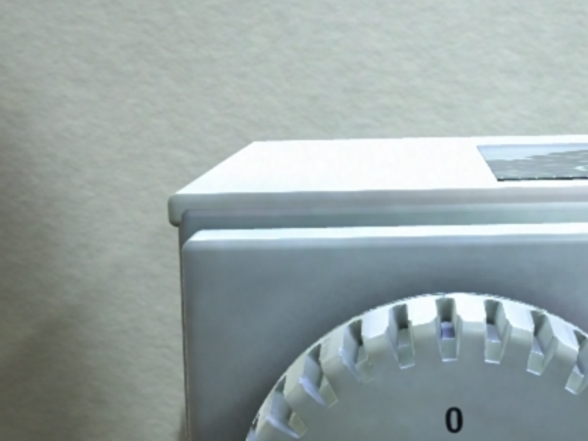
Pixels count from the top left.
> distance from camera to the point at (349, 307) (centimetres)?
21.5
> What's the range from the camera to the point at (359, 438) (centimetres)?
18.3
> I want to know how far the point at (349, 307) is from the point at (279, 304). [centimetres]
1.0
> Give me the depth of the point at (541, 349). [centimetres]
18.6
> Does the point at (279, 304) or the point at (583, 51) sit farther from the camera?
point at (583, 51)
